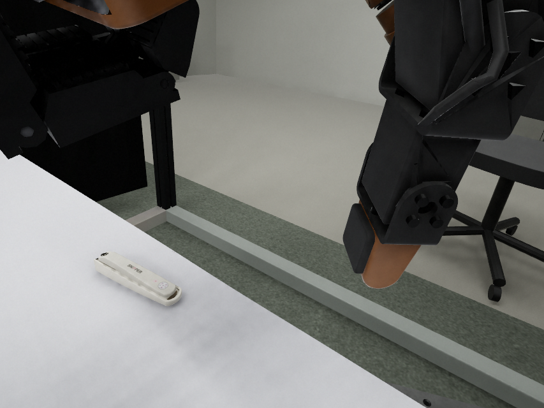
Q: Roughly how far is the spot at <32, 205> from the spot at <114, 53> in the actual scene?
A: Approximately 24.3 cm.
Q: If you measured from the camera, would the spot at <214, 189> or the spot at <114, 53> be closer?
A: The spot at <114, 53>.
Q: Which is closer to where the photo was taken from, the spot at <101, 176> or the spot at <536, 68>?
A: The spot at <536, 68>.
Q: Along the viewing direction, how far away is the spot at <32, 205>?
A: Approximately 32.3 cm.
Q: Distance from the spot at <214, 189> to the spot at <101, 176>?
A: Approximately 59.0 cm.
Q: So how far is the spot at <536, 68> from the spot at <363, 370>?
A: Approximately 16.9 cm.
